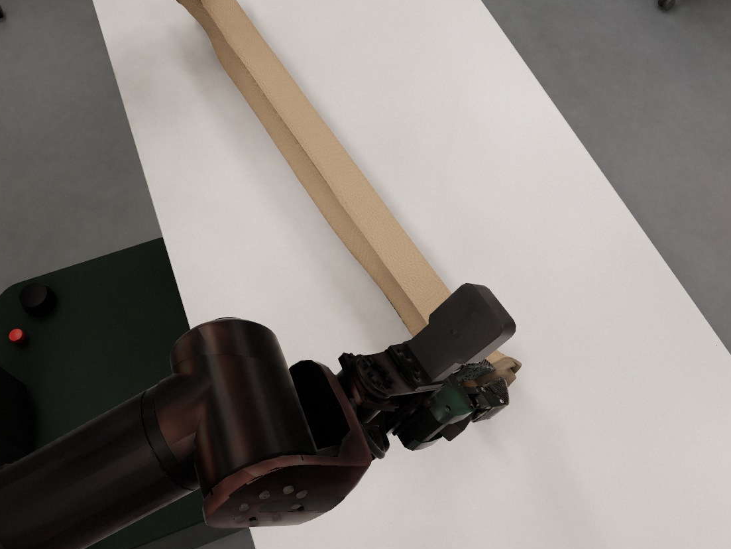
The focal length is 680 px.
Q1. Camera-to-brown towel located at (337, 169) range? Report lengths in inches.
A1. 34.4 inches

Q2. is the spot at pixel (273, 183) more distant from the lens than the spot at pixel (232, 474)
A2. yes

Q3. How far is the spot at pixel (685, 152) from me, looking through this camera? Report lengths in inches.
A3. 78.4 inches

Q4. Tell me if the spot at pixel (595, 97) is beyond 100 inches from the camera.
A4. no

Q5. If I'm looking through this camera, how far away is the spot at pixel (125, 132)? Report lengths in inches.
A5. 79.6 inches

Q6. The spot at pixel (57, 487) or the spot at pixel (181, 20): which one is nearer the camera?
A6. the spot at pixel (57, 487)

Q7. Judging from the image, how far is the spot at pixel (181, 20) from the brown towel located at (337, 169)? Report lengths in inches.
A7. 18.2 inches

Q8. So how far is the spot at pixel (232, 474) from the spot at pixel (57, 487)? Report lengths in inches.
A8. 5.0 inches

